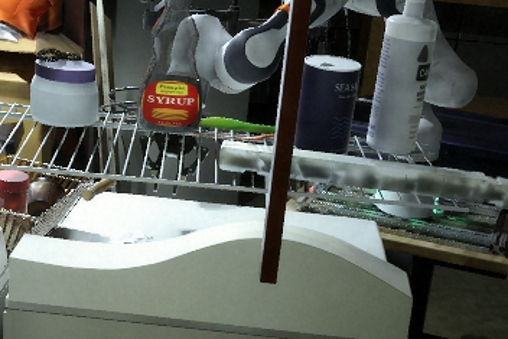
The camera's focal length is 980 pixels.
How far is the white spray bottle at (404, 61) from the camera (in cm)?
145.0
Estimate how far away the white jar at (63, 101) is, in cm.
148.4
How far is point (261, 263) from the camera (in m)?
1.342
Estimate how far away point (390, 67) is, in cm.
148.1
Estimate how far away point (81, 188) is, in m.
1.861
